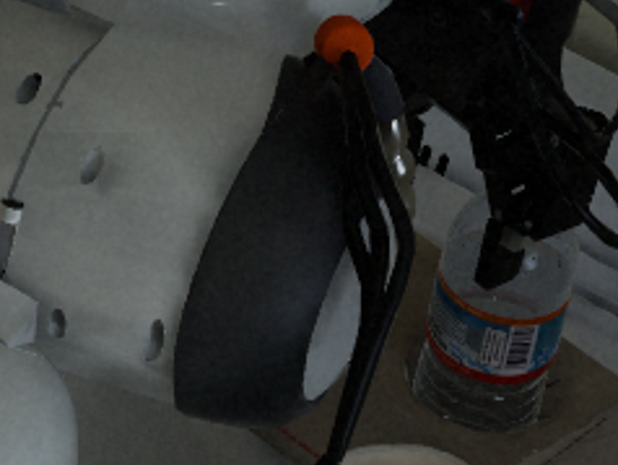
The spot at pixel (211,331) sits 5.0 ft from the camera.
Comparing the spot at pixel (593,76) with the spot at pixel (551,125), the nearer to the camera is the spot at pixel (551,125).
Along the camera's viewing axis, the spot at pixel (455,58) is 6.4 ft out.
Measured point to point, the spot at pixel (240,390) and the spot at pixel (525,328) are 2.5 ft apart.
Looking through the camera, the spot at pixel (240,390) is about 5.0 ft away.
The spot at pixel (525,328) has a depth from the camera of 7.4 ft.
